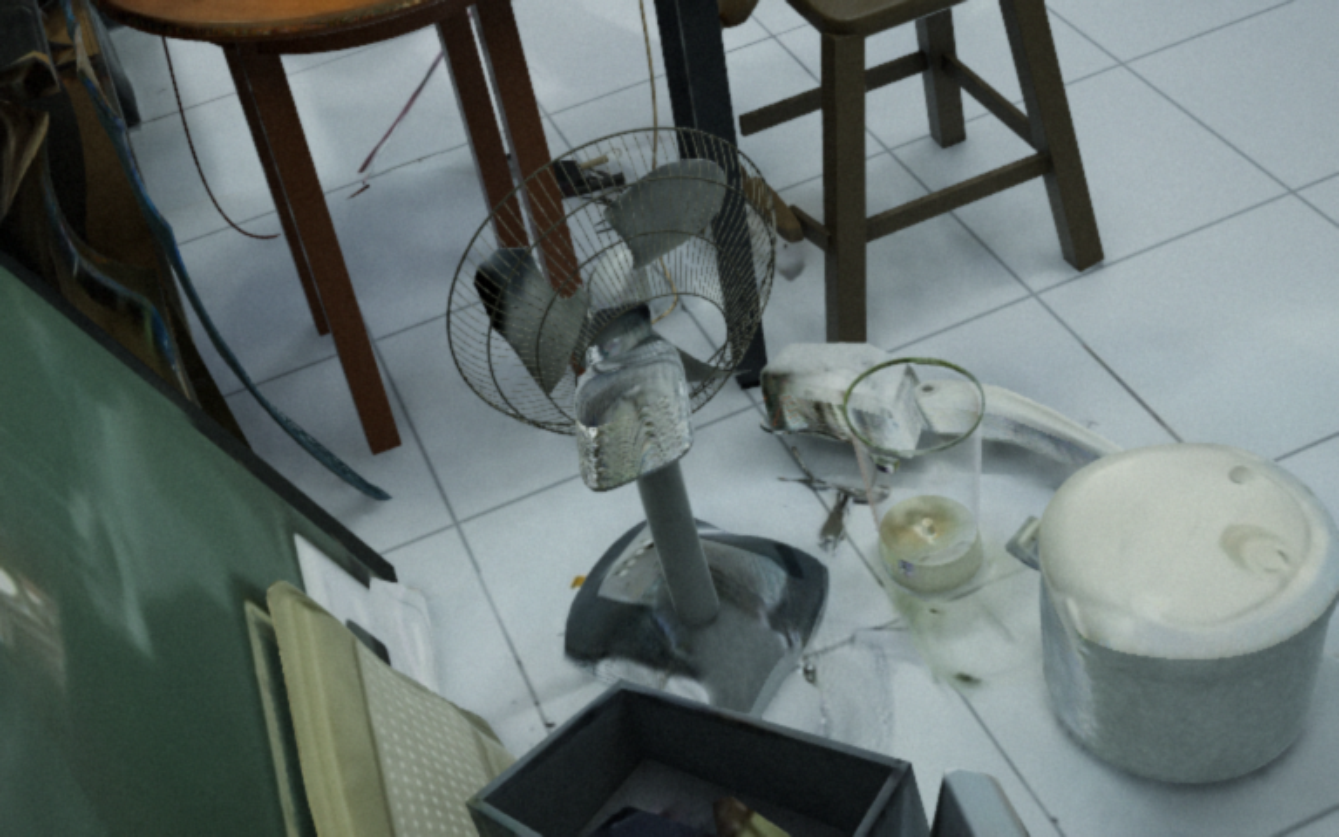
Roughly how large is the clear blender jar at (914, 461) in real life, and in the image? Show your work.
Actual size ≈ 26.2 cm
Opposite edges: (914, 357), (914, 591)
Size in pixels = 591 - 357 = 234 px
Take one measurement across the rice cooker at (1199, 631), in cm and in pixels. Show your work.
Actual size ≈ 32.6 cm
Opposite edges: (1144, 446), (1241, 773)
Size in pixels = √((1241 - 1144)² + (773 - 446)²) = 341 px
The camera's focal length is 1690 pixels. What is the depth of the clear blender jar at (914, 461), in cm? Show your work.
Depth = focal length × actual size / size in pixels = 1690 × 26.2 / 234 = 189.2 cm
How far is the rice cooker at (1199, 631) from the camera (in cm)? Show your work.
Depth = focal length × actual size / size in pixels = 1690 × 32.6 / 341 = 161.6 cm
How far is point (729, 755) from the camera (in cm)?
144.3
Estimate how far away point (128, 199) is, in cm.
213.8
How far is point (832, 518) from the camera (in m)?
1.977
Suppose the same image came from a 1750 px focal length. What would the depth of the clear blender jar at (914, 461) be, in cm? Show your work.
Depth = focal length × actual size / size in pixels = 1750 × 26.2 / 234 = 195.9 cm
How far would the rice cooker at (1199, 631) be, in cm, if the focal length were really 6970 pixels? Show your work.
Depth = focal length × actual size / size in pixels = 6970 × 32.6 / 341 = 666.3 cm
